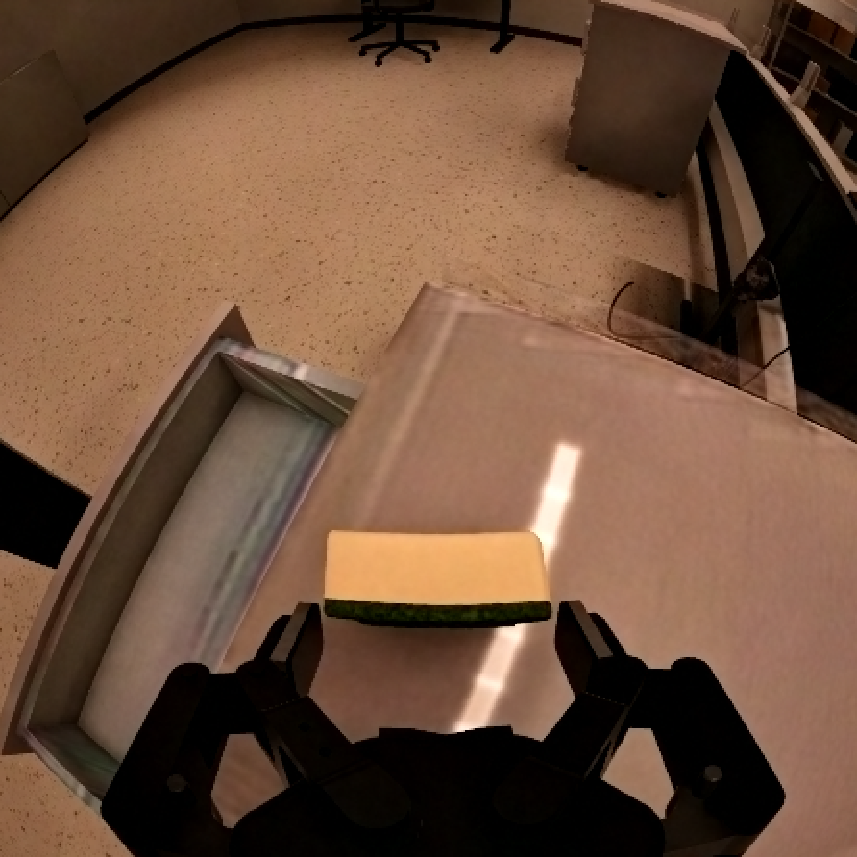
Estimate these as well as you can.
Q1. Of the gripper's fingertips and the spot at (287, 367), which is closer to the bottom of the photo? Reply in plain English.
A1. The gripper's fingertips are nearer the bottom of the photo than the spot at (287, 367).

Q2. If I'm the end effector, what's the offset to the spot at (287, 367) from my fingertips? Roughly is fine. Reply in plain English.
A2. Reaching the spot at (287, 367) means the fingers travel 15 centimeters to the left, 8 centimeters up and 31 centimeters forward.

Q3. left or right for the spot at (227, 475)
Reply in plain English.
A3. From the hand's current position, the spot at (227, 475) is to the left.

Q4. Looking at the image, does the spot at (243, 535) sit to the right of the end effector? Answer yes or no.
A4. No.

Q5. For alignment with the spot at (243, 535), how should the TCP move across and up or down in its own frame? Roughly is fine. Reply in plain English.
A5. To center the spot at (243, 535) on the tool axis, the gripper moves 21 centimeters to the left and 10 centimeters down.

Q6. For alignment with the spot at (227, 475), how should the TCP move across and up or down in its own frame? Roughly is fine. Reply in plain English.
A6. To line the gripper up with the spot at (227, 475) in its own frame, it should move 24 centimeters to the left and 4 centimeters down.

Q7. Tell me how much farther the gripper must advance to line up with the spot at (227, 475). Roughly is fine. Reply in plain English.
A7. The forward distance from the fingertips along the tool axis to the spot at (227, 475) is 33 centimeters.

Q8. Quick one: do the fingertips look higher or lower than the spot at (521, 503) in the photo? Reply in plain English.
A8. In the photo, the fingertips appear lower than the spot at (521, 503).

